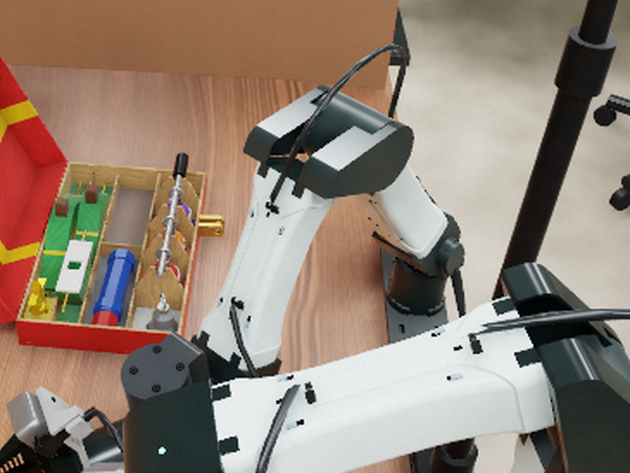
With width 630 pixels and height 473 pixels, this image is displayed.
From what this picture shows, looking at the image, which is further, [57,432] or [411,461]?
[411,461]

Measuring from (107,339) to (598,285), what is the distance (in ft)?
5.115

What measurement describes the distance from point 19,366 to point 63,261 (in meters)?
0.144

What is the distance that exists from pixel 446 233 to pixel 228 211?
1.134 feet

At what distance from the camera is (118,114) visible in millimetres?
1529

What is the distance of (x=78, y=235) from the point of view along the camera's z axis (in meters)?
1.271

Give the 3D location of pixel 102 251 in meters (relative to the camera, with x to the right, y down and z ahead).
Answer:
(-0.259, 0.018, 1.281)

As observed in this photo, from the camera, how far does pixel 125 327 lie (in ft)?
3.949

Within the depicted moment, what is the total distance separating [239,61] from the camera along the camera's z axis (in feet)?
5.300

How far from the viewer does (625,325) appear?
93.44 inches

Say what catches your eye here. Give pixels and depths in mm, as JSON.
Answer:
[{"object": "small tree tier", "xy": [80, 258], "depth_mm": 1210}, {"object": "blue tube", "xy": [123, 261], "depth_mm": 1242}]

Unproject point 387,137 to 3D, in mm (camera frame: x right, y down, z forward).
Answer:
(61, -84, 905)

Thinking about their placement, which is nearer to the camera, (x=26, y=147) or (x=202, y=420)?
(x=202, y=420)

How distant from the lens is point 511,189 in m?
2.705

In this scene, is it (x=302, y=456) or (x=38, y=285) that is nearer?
(x=302, y=456)

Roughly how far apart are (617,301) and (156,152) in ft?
4.377

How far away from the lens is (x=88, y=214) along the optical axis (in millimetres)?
1275

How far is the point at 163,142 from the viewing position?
148.8cm
